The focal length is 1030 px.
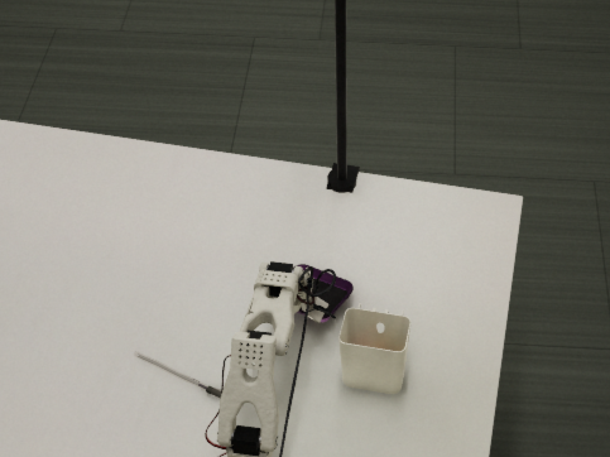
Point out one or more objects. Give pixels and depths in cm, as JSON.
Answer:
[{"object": "white box", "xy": [374, 350], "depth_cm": 134.9}]

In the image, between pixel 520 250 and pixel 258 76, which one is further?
pixel 258 76

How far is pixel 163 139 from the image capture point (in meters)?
2.835

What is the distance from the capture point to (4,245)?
1.634m

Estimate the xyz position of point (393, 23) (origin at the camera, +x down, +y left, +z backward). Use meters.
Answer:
(-0.625, -0.269, -3.149)

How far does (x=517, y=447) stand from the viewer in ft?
7.110

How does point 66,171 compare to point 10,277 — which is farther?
point 66,171

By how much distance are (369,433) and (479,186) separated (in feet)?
4.594

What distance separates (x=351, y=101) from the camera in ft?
9.566

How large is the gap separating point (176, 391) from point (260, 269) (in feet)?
0.759

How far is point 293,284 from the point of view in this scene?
1315 mm

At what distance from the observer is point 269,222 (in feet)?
5.404

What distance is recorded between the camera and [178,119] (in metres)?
2.888

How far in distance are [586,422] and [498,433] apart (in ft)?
0.644

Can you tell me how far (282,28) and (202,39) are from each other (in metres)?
0.241

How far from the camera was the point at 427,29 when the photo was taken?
10.248 ft

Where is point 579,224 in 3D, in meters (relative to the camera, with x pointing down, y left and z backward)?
(-0.011, -0.693, -2.581)

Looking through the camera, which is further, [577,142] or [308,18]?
[308,18]
